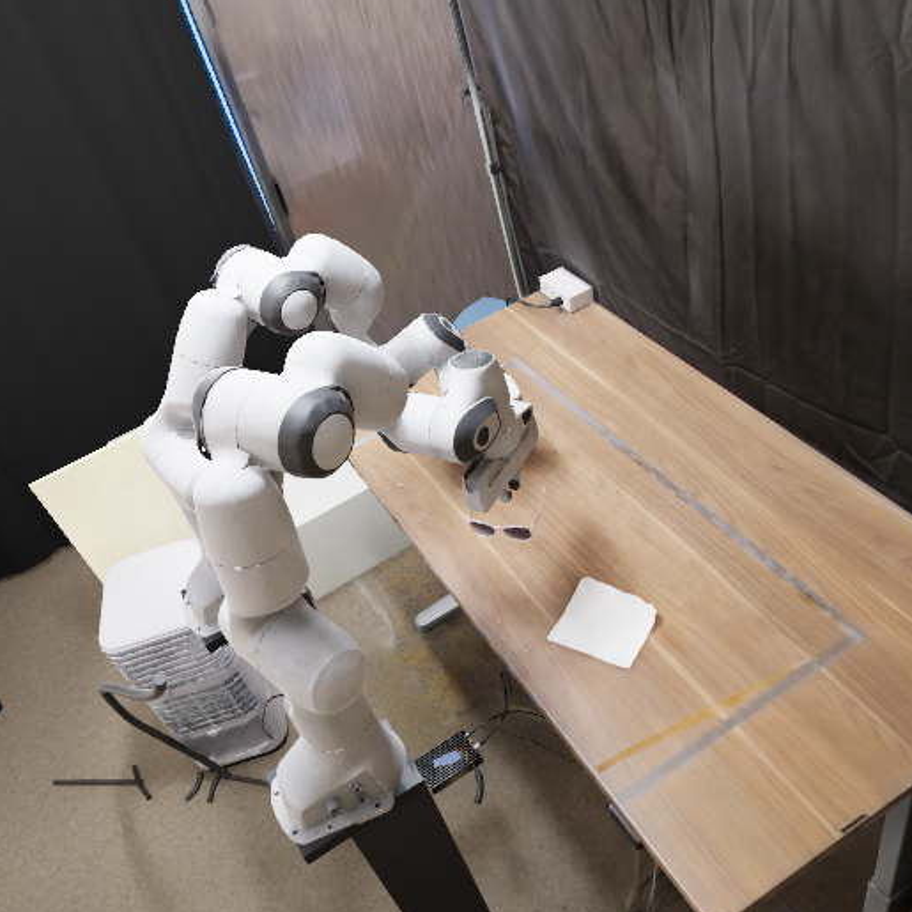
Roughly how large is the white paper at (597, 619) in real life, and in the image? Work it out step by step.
True size: about 15.2 cm
Endpoints: (566, 607), (645, 639)
Size in the image = sqrt((645 - 566)^2 + (639 - 607)^2) = 85 px
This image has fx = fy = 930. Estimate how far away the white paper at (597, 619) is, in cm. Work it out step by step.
Depth = focal length * true size / size in the image = 930 * 15.2 / 85 = 166.3 cm
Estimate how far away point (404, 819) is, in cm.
151.1
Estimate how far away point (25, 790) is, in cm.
271.3
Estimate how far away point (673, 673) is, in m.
1.515
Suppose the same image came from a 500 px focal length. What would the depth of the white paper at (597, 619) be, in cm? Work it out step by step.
Depth = focal length * true size / size in the image = 500 * 15.2 / 85 = 89.4 cm
